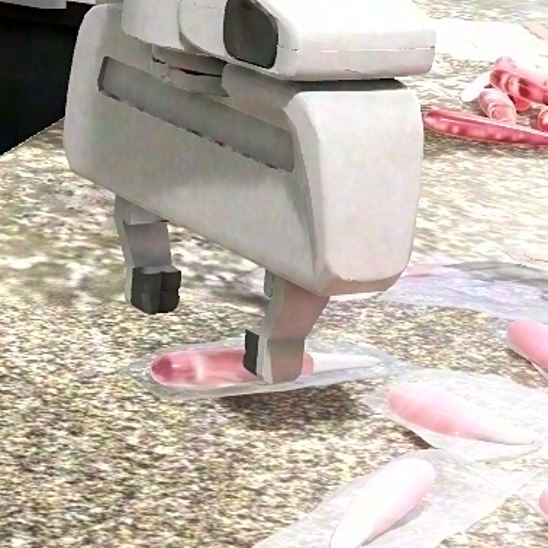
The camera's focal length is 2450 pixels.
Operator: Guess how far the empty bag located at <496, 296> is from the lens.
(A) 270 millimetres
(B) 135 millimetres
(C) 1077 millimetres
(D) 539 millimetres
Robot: C
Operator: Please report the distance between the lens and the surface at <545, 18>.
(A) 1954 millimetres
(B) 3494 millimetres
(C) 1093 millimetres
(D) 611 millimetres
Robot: A
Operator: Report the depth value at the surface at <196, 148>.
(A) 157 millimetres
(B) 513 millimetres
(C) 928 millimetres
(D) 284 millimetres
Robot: C
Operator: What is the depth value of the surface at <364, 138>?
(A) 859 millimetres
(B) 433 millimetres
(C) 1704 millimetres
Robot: A
